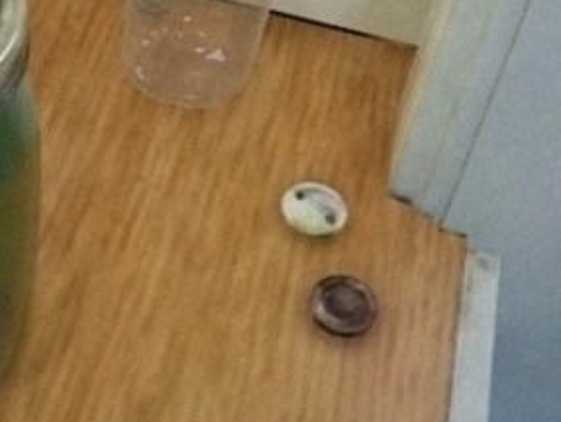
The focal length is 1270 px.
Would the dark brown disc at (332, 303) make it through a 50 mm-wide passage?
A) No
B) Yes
B) Yes
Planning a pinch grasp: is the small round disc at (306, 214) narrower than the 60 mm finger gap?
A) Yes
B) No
A) Yes
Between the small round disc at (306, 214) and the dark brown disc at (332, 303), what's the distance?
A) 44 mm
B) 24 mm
A) 44 mm
